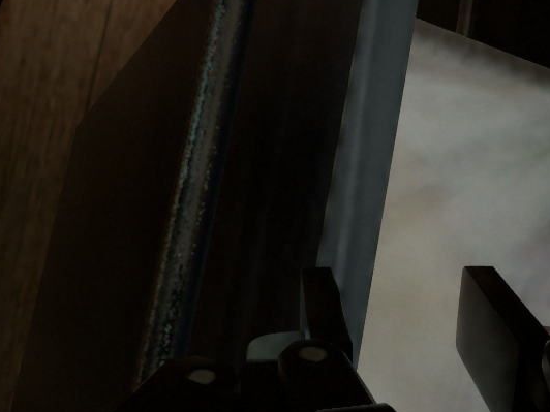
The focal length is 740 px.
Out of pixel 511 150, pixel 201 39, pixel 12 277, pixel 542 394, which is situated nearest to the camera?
pixel 542 394

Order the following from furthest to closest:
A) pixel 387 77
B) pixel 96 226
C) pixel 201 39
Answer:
pixel 96 226, pixel 201 39, pixel 387 77

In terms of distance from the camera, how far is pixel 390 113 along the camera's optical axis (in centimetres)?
22.4

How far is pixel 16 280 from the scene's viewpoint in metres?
0.99

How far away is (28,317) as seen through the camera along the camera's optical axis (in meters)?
1.00

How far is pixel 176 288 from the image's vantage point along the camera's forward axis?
22.7 centimetres

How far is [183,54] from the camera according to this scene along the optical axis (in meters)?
0.45

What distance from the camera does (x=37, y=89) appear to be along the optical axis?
1.03m

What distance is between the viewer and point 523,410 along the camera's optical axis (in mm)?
134

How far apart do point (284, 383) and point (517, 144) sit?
1.537ft

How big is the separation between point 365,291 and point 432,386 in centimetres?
39.4

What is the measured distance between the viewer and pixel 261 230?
10.08 inches

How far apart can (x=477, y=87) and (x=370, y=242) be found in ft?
0.96

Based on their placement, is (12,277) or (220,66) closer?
(220,66)

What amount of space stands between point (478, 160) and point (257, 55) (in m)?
0.32

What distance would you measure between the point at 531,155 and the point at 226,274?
33.9 centimetres

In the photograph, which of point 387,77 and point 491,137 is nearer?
point 387,77

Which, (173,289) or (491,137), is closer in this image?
(173,289)

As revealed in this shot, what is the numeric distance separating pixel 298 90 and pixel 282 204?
0.04 metres

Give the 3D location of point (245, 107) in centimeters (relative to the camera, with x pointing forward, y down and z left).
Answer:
(30.6, -4.1, 1.2)

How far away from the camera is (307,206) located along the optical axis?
0.737 feet

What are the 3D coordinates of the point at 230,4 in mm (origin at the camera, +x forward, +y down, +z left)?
(242, -66, 15)

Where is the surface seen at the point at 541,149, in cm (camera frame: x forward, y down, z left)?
(53.4, -4.1, -19.1)
